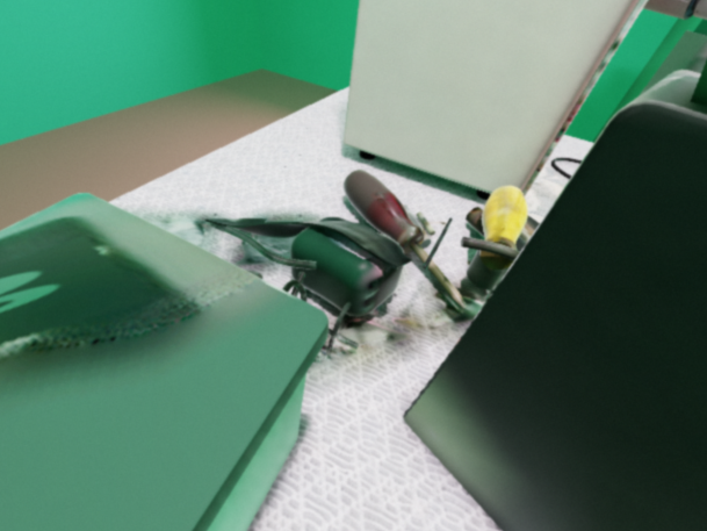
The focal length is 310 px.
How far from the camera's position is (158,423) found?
0.057 m

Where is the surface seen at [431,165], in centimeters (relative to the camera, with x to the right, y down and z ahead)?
(7.1, -9.1, 27.7)

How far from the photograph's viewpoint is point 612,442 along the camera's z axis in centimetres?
6.9

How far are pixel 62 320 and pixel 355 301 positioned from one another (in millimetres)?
111

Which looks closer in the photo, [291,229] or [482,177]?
[291,229]

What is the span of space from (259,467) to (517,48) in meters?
0.270

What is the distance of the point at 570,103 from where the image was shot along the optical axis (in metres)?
0.211

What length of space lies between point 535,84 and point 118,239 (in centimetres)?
25.8

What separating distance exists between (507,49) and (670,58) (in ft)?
2.045

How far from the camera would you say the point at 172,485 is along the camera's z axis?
0.051 meters

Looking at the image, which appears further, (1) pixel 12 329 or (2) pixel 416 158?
(2) pixel 416 158

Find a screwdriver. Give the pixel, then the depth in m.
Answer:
(399, 229), 0.211 m

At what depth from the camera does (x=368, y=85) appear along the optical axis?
257 millimetres

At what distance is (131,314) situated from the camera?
0.071 metres

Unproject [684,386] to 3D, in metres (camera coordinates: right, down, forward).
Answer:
(0.058, 0.021, 0.054)

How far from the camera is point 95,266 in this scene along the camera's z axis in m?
0.081

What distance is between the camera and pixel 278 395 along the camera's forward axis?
0.063m

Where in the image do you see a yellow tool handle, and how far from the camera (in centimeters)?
[504, 207], 19.7 centimeters

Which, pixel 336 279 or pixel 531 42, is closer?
pixel 336 279
